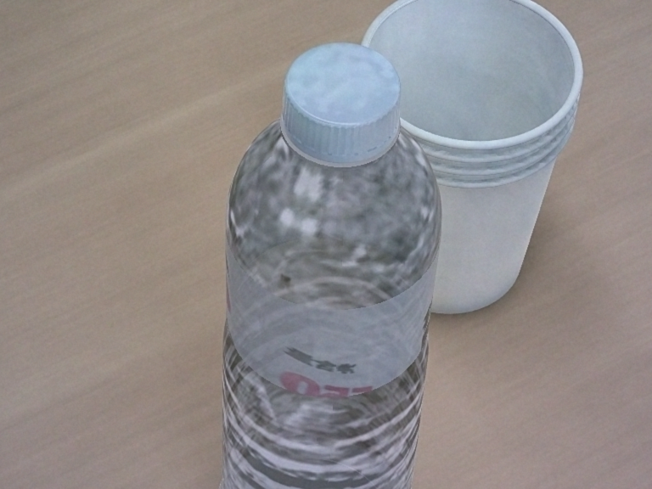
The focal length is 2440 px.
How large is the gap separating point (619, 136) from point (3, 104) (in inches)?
9.19

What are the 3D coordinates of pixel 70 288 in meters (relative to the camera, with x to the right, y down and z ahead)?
(-0.091, 0.016, 0.870)

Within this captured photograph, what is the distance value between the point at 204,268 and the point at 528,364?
122mm

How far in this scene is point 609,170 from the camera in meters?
0.914

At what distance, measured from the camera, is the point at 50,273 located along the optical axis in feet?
2.865

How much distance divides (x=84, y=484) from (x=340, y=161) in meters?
0.221

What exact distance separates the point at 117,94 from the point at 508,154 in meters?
0.198

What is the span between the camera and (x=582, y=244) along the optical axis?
2.924 ft

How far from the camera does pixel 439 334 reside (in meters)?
0.862

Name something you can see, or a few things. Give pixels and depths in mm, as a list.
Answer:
- clear bottle (312, 234): 652 mm

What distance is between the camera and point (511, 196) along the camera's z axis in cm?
81.5

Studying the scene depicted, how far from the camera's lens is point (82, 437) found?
0.829 meters

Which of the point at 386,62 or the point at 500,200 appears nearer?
the point at 386,62

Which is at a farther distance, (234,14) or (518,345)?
(234,14)

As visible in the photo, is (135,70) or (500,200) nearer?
(500,200)

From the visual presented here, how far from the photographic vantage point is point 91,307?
86.4 centimetres

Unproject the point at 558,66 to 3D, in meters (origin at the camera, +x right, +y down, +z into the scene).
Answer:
(0.079, -0.060, 0.827)

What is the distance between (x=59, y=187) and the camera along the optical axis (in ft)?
2.951
